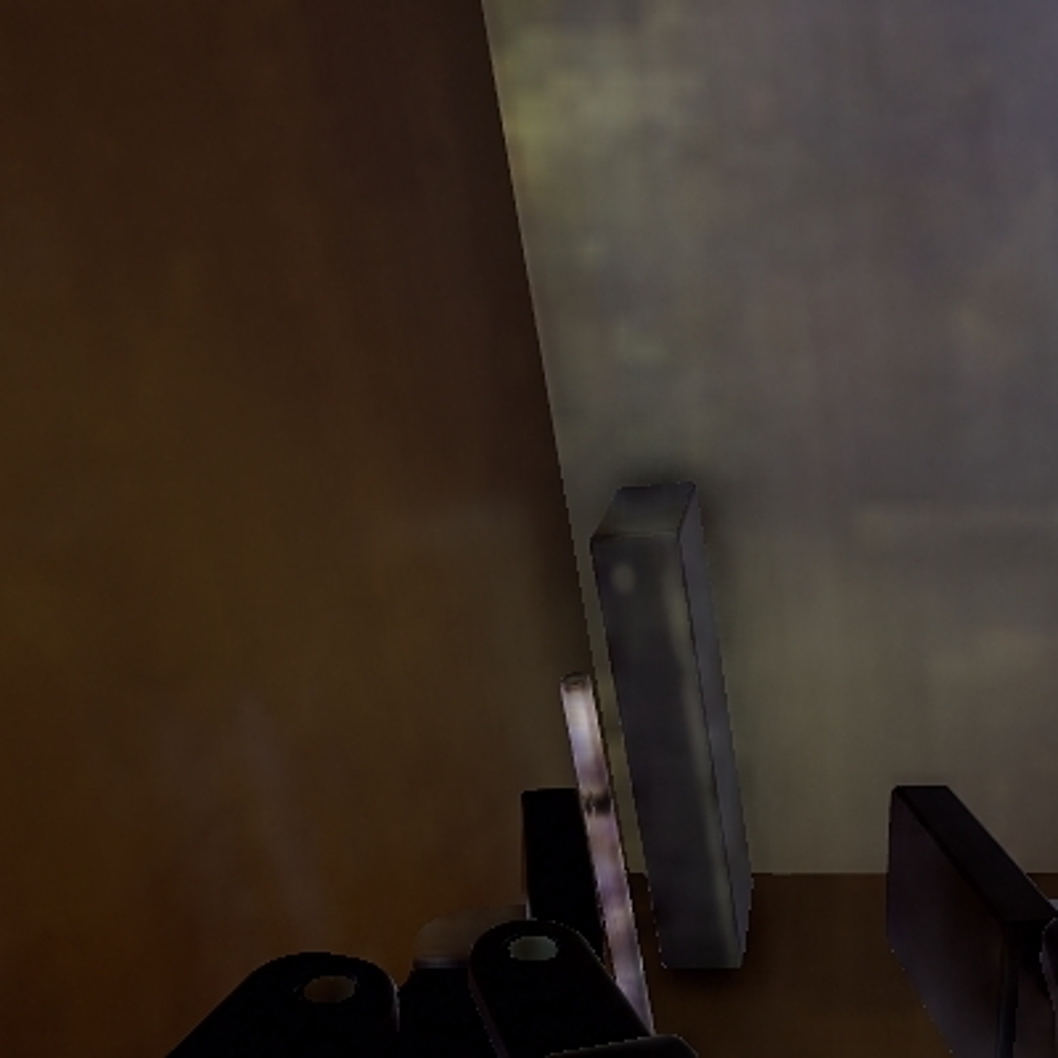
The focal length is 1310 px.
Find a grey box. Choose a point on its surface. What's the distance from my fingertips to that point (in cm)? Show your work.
Where the fingertips would meet: at (728, 856), depth ≈ 16.7 cm
Grey box: at (702, 768), depth ≈ 32.7 cm
Ahead = object depth − fingertip depth = 32.7 − 16.7 = 16.0 cm
Right of the fingertips ≈ 2.2 cm
Down from the fingertips ≈ 1.8 cm
Straight-line distance = √(ahead² + right² + down²) = √(16.0² + 2.2² + 1.8²) = 16.3 cm
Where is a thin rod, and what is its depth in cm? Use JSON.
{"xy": [599, 813], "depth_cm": 22.6}
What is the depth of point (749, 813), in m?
0.380
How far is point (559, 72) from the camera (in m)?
0.320
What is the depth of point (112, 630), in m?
0.155
